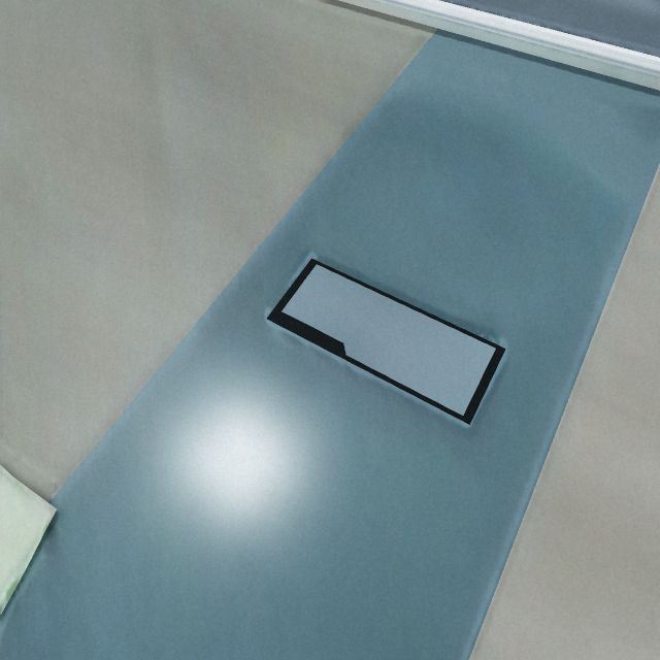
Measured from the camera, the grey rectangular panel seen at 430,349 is 59cm away.
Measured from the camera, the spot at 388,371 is 58cm away.
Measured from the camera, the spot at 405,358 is 58cm away.
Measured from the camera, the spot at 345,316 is 62cm away.
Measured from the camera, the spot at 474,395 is 56cm away.
